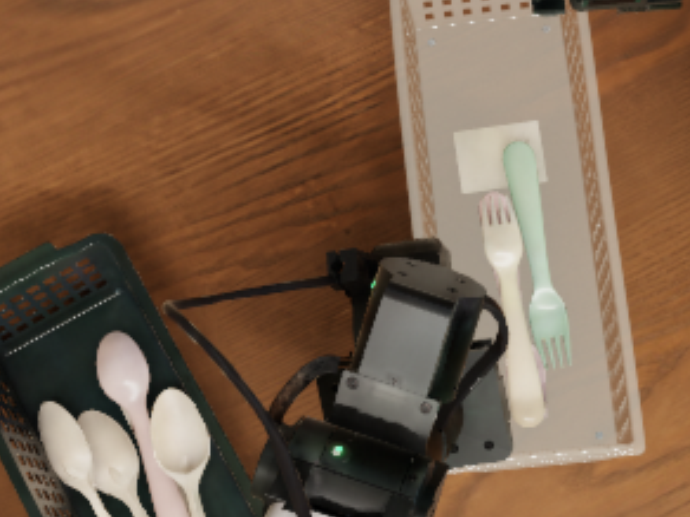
Q1. Distance of the surface at x=218, y=402 from the lens? Give it in m. A rough figure will do. Digits only.
A1. 1.3

Q2. Range to the pale pink spoon at x=119, y=381? Give it in m. A rough figure will do. Digits only.
A2. 1.3

Q3. how far the white fork at x=532, y=414 from the pale pink spoon at x=119, y=381
Give it in m. A rough figure will do. Digits only.
A3. 0.3

